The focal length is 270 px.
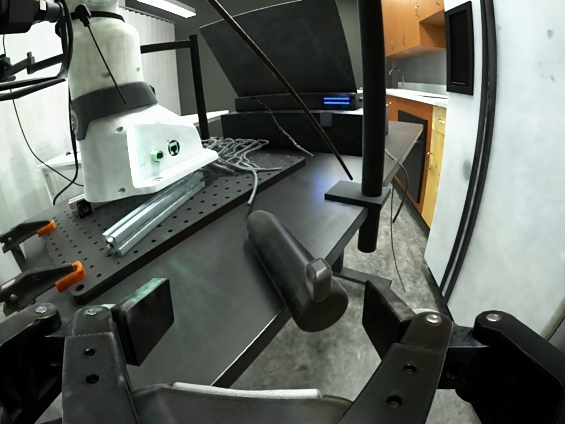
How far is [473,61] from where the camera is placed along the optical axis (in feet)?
2.166

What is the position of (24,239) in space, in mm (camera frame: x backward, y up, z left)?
(-288, -45, 414)

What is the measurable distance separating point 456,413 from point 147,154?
115.2 centimetres

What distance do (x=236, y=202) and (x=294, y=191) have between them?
9.0cm

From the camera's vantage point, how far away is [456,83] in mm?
817

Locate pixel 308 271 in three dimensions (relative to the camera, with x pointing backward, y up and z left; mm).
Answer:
(-158, -36, -16)

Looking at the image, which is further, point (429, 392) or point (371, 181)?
point (371, 181)

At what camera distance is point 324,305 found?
16.4cm

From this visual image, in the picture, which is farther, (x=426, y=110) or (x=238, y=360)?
(x=426, y=110)

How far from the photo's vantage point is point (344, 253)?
1582 mm

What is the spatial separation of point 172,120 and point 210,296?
258mm

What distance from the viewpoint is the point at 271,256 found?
0.689ft

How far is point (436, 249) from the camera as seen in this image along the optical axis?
1147 mm

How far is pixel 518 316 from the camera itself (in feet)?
1.641

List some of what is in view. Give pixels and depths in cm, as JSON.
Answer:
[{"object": "black cylinder", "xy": [282, 259], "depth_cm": 19.9}]

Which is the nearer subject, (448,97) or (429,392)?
(429,392)

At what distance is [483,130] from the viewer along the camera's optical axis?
0.693 meters

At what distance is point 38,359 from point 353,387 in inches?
40.30
